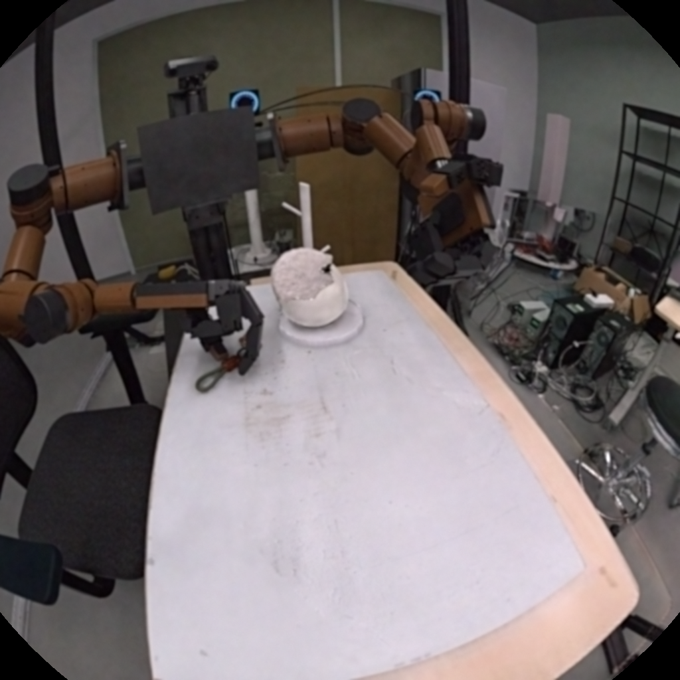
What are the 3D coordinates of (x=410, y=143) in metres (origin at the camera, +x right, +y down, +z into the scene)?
(0.190, -0.529, 0.671)

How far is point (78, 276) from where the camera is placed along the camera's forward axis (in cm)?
121.3

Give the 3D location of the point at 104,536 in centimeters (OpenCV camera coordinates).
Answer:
(-48.0, 40.1, 38.2)

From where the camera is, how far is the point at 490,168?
34.3 centimetres

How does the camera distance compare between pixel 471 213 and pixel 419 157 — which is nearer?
pixel 471 213

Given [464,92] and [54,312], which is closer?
[54,312]

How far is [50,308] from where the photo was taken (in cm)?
28.6

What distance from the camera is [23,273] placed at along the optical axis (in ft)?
1.308

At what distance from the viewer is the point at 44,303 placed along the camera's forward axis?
0.909 ft

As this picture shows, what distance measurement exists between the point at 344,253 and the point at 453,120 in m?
1.824

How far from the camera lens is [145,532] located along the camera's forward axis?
0.419 m

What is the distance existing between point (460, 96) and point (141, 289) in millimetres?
1493

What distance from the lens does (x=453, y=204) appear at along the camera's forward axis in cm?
40.7

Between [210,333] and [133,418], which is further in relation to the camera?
[133,418]

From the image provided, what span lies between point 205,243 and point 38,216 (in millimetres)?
675

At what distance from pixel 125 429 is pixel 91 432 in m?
0.123

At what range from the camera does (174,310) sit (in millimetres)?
1128
